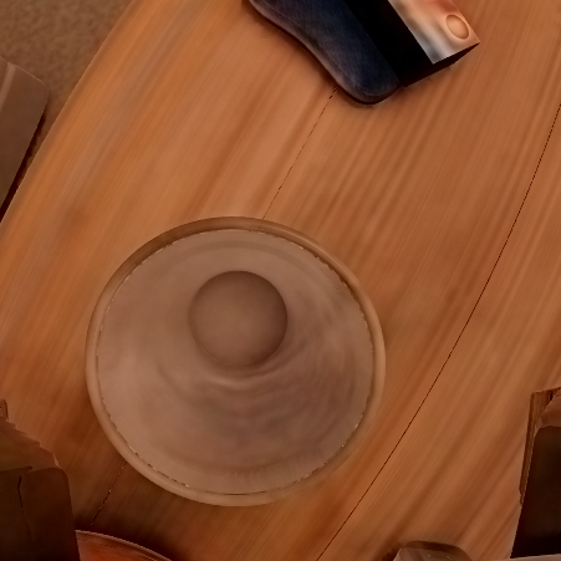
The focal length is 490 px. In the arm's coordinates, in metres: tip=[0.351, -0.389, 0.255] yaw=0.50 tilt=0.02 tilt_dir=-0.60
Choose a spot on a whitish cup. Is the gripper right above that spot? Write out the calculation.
Whitish cup: pixel (190, 388)
Going straight down, the gripper lands at: (257, 339)
Gap right in the picture ≈ -0.034 m
Gap up in the picture ≈ -0.017 m
Picture right, in the arm's axes = (cos(yaw), sin(yaw)) = (cos(0.50), sin(0.50)) = (0.878, 0.479)
Picture up, in the arm's axes = (-sin(yaw), cos(yaw)) = (-0.479, 0.878)
Move = gap right × picture right + gap up × picture up = -0.034 × (0.878, 0.479) + (-0.017) × (-0.479, 0.878) = (-0.022, -0.031) m
Target = tip + move = (0.351, -0.389) + (-0.022, -0.031) = (0.329, -0.420) m
Distance to move = √((-0.022)² + (-0.031)²) = 0.038 m
Lined up (within 0.02 m)? 0.038 ≥ 0.02, so no
